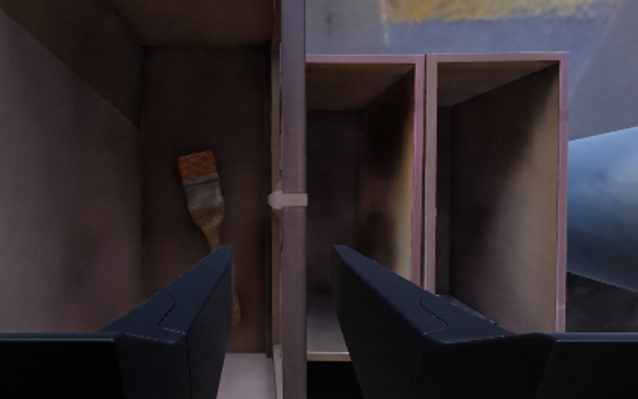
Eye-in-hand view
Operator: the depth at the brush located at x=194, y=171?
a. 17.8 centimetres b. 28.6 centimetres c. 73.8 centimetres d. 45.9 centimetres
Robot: b
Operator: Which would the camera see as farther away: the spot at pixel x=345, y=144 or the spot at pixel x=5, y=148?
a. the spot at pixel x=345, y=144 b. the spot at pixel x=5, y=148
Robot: a
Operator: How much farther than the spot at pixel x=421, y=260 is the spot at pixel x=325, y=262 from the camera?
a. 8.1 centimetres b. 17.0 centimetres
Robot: b
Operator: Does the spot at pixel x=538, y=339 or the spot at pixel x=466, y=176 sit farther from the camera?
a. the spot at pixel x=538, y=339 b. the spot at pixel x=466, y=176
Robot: b
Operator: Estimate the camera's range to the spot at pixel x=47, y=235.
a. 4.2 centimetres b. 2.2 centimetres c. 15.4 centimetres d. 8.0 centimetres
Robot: c
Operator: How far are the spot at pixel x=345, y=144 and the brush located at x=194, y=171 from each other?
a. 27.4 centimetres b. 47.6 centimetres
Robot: a
